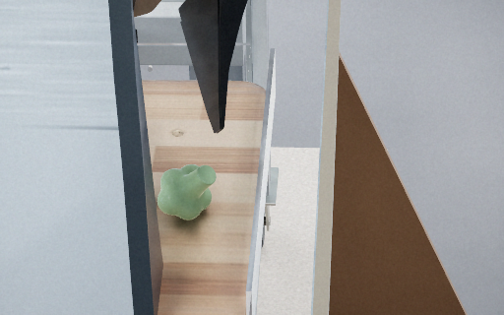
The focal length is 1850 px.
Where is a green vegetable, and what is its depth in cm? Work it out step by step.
Position in the image: (177, 187)
Edge pixels: (180, 218), (191, 164)
Span in the image = sqrt((191 - 180)^2 + (218 - 164)^2) = 55 px
True span: about 3.2 cm
Distance = focal length * true span / span in the image = 1850 * 3.2 / 55 = 107.6 cm
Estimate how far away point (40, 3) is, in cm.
88.4
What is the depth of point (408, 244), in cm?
129.9
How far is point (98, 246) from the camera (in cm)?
96.1
